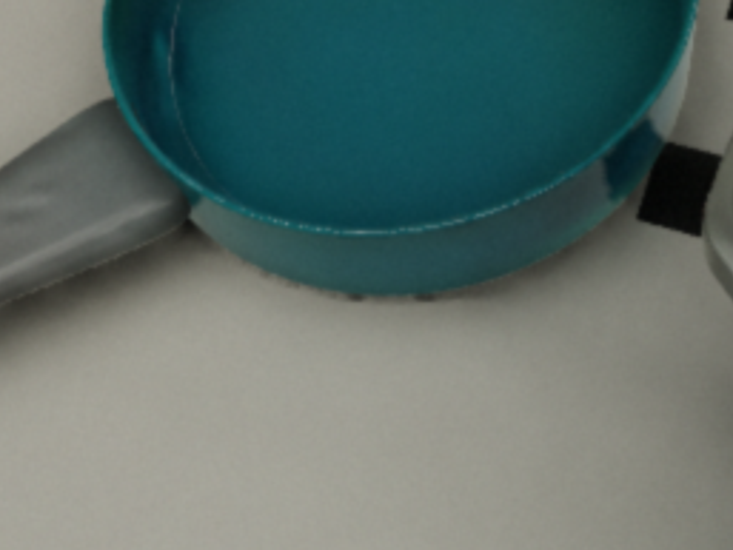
What is the depth value of the surface at x=135, y=406?
[A] 53 cm
[B] 28 cm
B
Does the surface at x=241, y=511 fall at a range of less than 10 cm from the camera?
[A] No
[B] Yes
A
Find the distance between the surface at x=223, y=249 and the camera.
[A] 55 cm
[B] 29 cm
B
distance from camera to the surface at x=414, y=52?
[A] 101 cm
[B] 56 cm
[C] 31 cm
C
What's the z-distance of the surface at x=574, y=400 from the camera?
[A] 15 cm
[B] 27 cm
B
Is the surface at x=426, y=47 more distant from the camera than 10 cm?
[A] No
[B] Yes
B
Please report the distance between the lens and the surface at x=189, y=448.
[A] 10 cm
[B] 16 cm
[C] 27 cm
C
